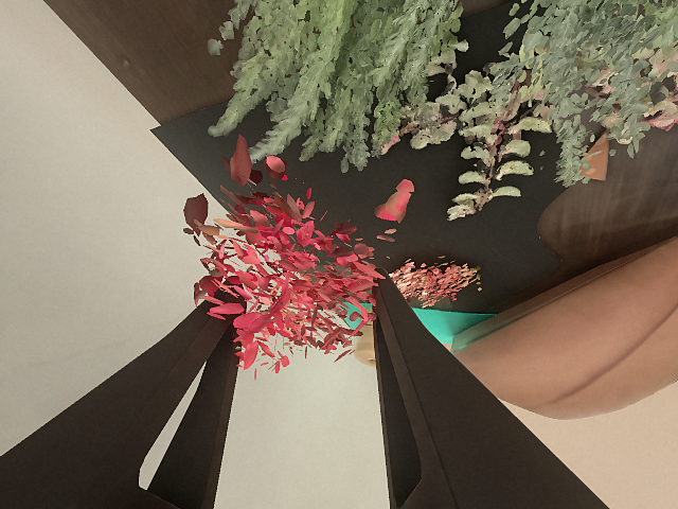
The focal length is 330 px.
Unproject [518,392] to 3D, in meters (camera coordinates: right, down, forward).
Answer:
(0.226, 0.174, 0.410)

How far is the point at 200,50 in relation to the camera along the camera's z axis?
0.802 feet

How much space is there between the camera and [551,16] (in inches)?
3.63

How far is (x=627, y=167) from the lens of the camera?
0.244 meters

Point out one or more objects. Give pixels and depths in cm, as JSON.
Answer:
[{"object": "red flower", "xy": [359, 285], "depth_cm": 10.0}, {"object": "green foliage", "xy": [617, 28], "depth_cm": 8.8}]

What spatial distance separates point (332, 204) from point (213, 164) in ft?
0.429

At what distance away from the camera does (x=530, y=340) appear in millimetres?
369

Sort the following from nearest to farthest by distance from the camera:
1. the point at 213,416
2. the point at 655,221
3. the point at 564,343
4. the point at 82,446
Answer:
1. the point at 82,446
2. the point at 213,416
3. the point at 655,221
4. the point at 564,343

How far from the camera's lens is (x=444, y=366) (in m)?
0.063

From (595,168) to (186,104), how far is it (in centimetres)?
33.9

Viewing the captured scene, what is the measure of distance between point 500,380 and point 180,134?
466 mm

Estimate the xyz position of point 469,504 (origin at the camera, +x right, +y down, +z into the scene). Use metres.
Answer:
(0.016, 0.031, 0.040)

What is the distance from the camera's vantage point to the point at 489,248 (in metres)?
0.353

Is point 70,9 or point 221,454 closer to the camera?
point 221,454

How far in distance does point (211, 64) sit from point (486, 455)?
29.5 cm

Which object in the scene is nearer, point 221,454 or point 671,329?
point 221,454

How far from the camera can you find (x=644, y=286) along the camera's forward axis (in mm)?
283

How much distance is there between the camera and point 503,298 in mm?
429
